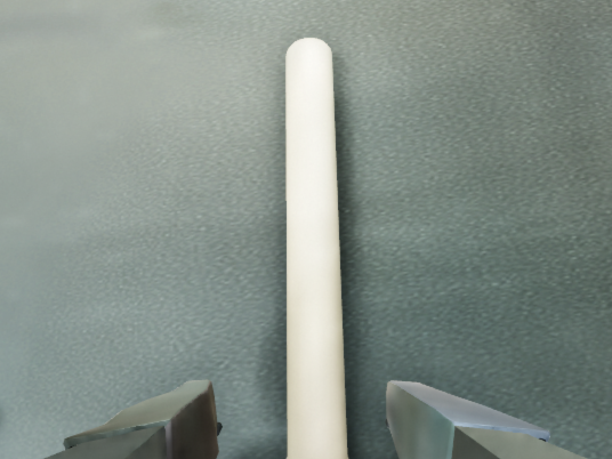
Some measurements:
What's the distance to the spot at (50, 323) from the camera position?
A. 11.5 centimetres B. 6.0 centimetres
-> A
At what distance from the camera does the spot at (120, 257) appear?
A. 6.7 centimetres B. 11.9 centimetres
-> B
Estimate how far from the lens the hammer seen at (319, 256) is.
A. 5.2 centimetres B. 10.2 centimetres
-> B
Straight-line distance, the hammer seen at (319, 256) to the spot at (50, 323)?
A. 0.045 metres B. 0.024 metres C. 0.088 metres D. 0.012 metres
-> C
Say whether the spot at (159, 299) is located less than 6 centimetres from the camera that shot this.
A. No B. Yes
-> A
